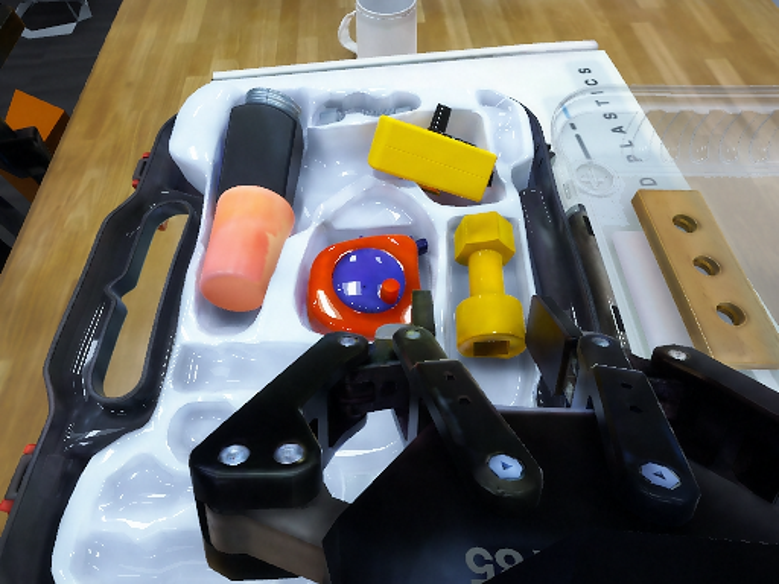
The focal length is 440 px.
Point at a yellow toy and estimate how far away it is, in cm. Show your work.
Location: (413, 160)
Edge pixels: (375, 128), (492, 167)
Span in the image = √((492 - 375)² + (167 - 128)²) = 123 px
Physical span ≈ 6.3 cm
Depth = focal length · physical span / span in the image = 440 · 6.3 / 123 = 22.5 cm
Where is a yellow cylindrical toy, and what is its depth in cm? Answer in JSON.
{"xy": [498, 327], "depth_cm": 17.2}
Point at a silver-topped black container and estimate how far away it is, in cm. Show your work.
Location: (265, 125)
Edge pixels: (225, 142), (302, 155)
Span in the image = √((302 - 225)² + (155 - 142)²) = 78 px
Physical span ≈ 4.3 cm
Depth = focal length · physical span / span in the image = 440 · 4.3 / 78 = 24.3 cm
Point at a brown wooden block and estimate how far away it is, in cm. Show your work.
Location: (658, 225)
Edge pixels: (654, 188), (752, 369)
Span in the image = √((752 - 654)² + (369 - 188)²) = 206 px
Physical span ≈ 11.7 cm
Depth = focal length · physical span / span in the image = 440 · 11.7 / 206 = 25.0 cm
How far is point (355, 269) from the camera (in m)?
0.20
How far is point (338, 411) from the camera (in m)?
0.12
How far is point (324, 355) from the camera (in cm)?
11.4
